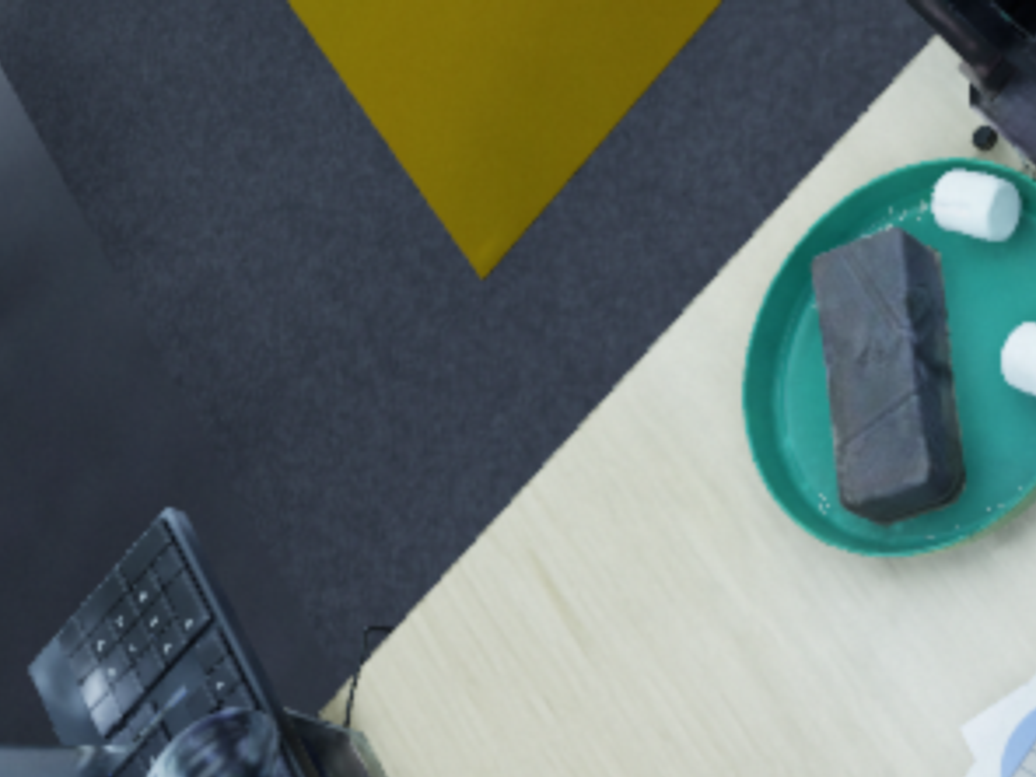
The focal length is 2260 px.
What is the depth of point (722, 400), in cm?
109.0
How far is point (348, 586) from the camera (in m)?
2.285
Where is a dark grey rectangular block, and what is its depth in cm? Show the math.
Pixel: (904, 411)
Edges: (873, 235), (906, 521)
Apparent size = √((906 - 873)² + (521 - 235)²) = 288 px
True size ≈ 13.0 cm
Depth = focal length × true size / apparent size = 2260 × 13.0 / 288 = 102.0 cm
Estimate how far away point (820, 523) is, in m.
1.027
